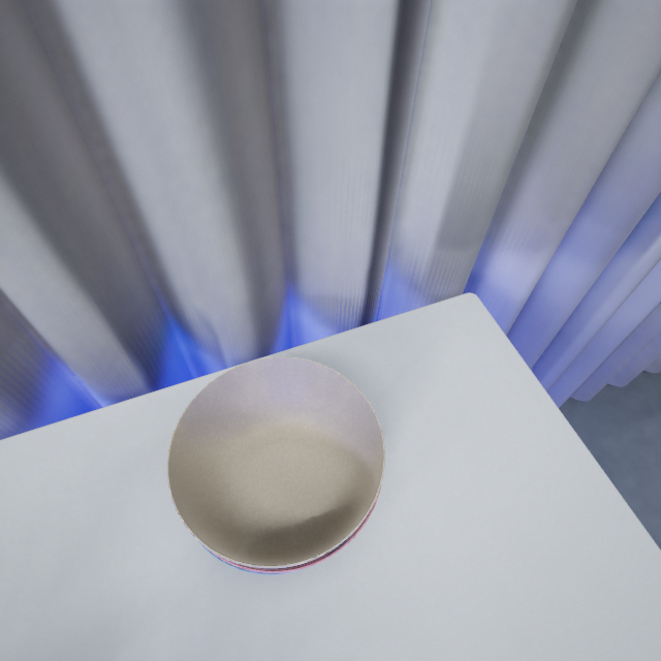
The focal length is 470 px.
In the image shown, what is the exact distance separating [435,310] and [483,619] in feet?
0.968

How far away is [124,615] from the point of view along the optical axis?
0.353 meters

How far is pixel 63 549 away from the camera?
37.8 cm

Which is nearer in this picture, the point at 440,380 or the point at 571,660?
the point at 571,660

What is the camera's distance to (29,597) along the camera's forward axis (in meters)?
0.358

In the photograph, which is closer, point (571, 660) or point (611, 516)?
point (571, 660)

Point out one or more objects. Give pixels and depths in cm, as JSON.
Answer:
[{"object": "beige bowl", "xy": [316, 469], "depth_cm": 38.1}]

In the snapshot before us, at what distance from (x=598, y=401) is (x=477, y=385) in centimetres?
104.6

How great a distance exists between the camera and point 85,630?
0.347m

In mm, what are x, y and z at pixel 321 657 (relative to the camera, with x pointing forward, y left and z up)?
(340, 6, -237)

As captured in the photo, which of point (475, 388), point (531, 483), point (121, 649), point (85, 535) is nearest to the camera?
point (121, 649)

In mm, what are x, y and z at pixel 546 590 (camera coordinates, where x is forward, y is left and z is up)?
(368, -170, -204)

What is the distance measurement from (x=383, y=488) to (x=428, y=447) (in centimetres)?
5.7

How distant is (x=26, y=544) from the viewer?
379 mm

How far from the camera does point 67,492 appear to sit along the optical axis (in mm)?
404

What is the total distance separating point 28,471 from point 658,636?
0.527m

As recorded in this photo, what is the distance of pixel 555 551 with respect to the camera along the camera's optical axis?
0.385 m

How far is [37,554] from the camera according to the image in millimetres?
376
